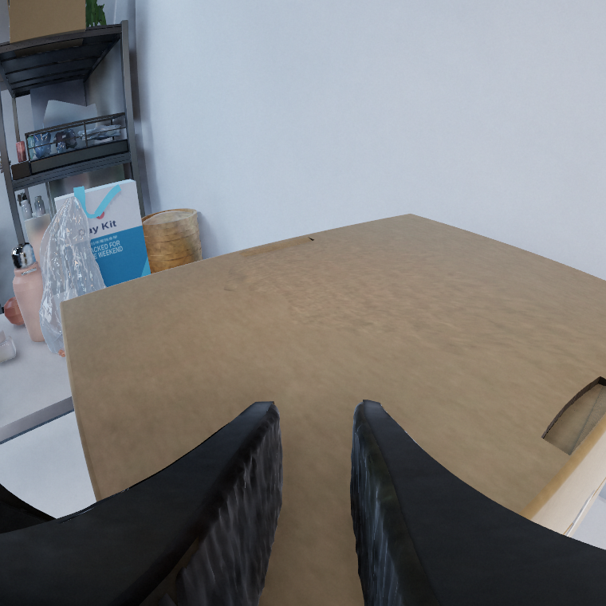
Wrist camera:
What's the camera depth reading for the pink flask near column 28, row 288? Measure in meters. Around 0.741 m.
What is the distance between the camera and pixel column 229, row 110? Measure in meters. That's 0.827 m.
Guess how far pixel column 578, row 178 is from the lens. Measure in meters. Around 0.335 m.
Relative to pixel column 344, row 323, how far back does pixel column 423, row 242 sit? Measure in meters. About 0.116 m.
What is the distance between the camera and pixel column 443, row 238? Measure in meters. The depth is 0.341 m.
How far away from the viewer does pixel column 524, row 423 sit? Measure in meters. Approximately 0.138 m.
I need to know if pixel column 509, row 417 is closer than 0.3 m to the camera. Yes
